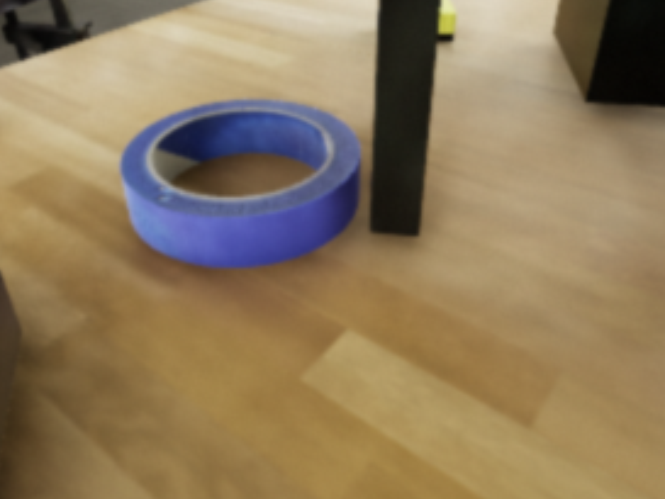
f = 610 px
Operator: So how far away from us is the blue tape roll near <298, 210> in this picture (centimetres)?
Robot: 23.0 cm
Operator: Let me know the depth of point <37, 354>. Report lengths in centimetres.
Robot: 20.5 cm
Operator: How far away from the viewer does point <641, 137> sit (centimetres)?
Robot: 32.3 cm
